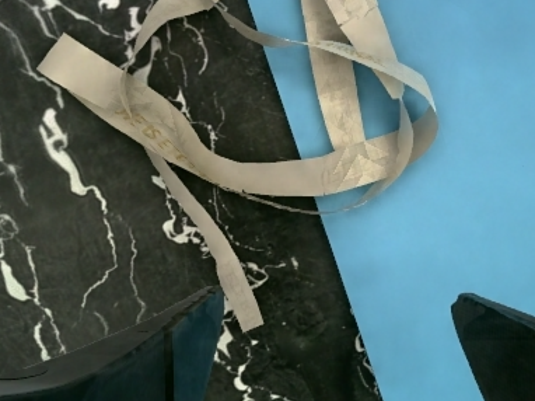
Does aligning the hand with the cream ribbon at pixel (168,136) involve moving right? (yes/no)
No.
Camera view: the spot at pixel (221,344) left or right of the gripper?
Left.
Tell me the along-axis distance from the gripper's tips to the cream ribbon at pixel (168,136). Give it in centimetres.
10.5 centimetres.
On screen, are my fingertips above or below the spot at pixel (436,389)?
Above.
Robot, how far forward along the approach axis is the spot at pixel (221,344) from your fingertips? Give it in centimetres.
3.1 centimetres.
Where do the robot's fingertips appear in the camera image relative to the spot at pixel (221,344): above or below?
Above.
